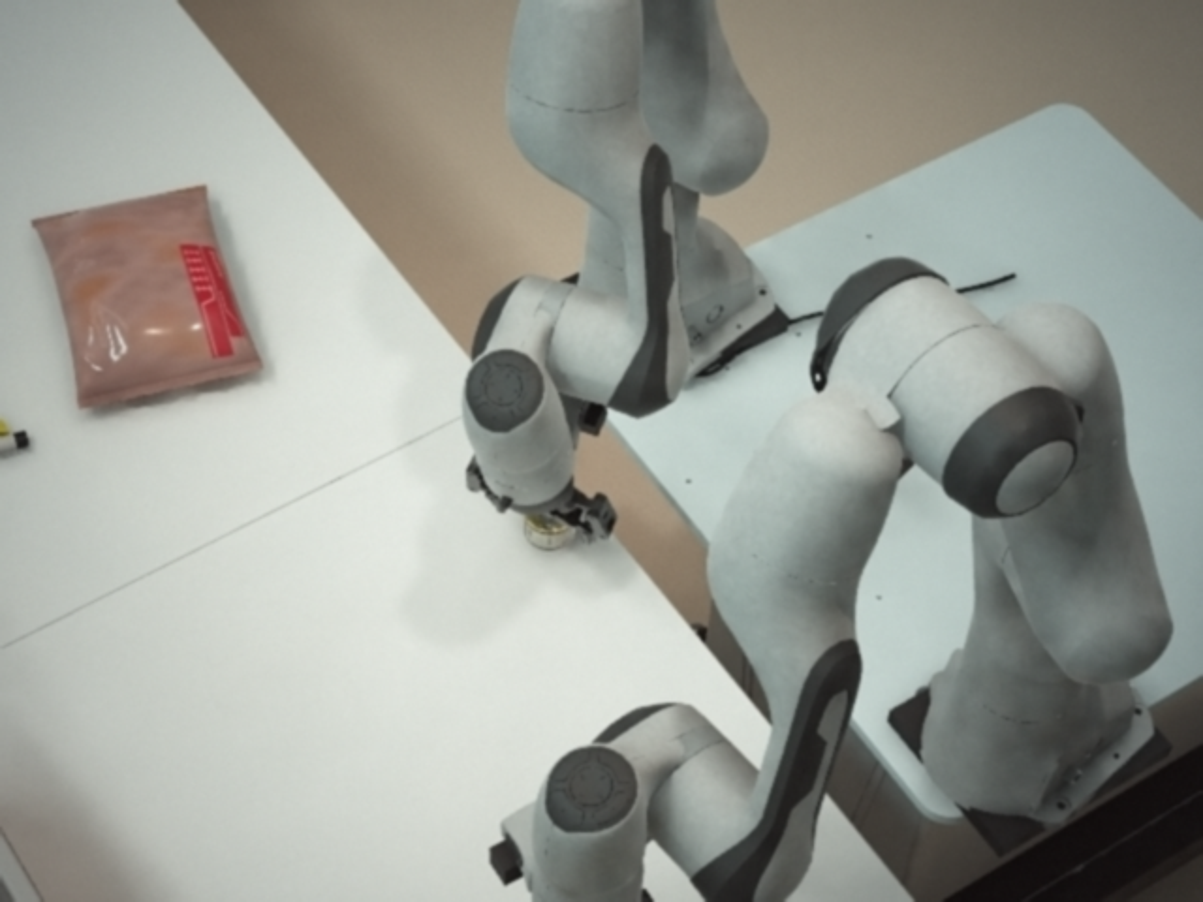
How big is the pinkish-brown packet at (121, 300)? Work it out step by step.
Real size: about 17.3 cm
Edges: (63, 315), (229, 273)
Apparent size = sqrt((229 - 63)^2 + (315 - 273)^2) = 171 px
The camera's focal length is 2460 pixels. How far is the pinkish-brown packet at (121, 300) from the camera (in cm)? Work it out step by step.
Depth = focal length * real size / apparent size = 2460 * 17.3 / 171 = 248.9 cm
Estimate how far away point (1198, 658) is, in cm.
237.9
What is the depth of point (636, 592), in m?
2.39
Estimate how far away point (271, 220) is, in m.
2.67
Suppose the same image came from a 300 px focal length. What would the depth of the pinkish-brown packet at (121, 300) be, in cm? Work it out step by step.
Depth = focal length * real size / apparent size = 300 * 17.3 / 171 = 30.4 cm
